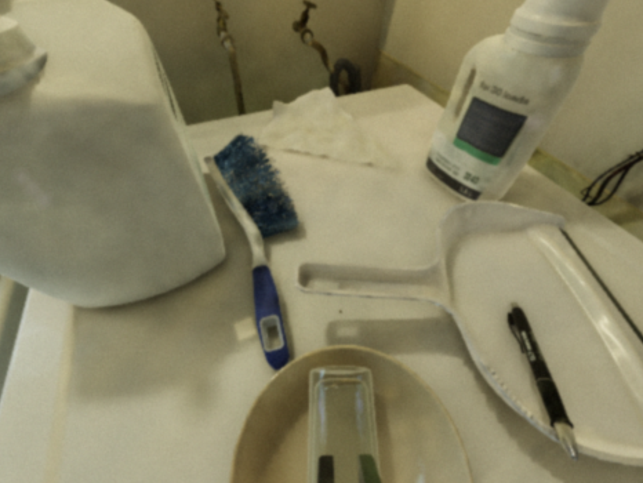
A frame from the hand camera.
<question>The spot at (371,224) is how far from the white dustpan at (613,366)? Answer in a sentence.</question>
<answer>The distance separating the white dustpan at (613,366) and the spot at (371,224) is roughly 26.3 centimeters.</answer>
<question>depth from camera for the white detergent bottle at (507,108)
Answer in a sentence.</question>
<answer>From where the picture was taken, the white detergent bottle at (507,108) is about 27.9 centimeters away.</answer>
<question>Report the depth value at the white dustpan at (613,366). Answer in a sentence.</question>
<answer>The white dustpan at (613,366) lies at roughly 22.2 centimeters from the camera.</answer>
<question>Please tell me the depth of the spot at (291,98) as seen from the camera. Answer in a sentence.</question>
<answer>The range from the camera to the spot at (291,98) is 82.6 centimeters.</answer>
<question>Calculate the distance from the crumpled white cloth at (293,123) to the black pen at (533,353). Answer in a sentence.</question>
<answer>The distance of the crumpled white cloth at (293,123) from the black pen at (533,353) is about 46.8 centimeters.</answer>
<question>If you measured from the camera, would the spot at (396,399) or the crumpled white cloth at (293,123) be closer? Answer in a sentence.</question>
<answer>Looking at the spot at (396,399) and the crumpled white cloth at (293,123), the camera sits closer to the spot at (396,399).</answer>
